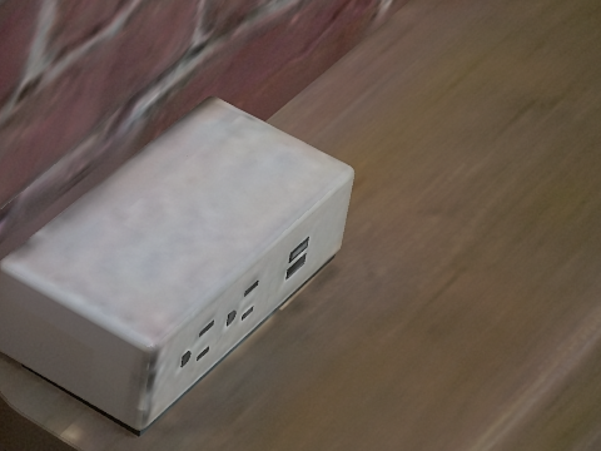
Question: How far back from the lens is pixel [361, 295]? (in millimeters) Digits only.
Answer: 1059

Question: What's the depth to pixel [561, 50]? (in millimeters) Digits only.
Answer: 1205

Question: Please verify whether the lens is less than 420 millimeters from the white power outlet box near [160, 295].
Answer: No.

Question: distance camera pixel [535, 327]
(in millimeters) Digits only.
Answer: 1060

Question: distance from camera to pixel [457, 331]? (in millimeters) Digits only.
Answer: 1052

Question: If I'm looking through this camera, how far away is pixel [564, 416]? (in millimeters) Digits only.
Answer: 1024

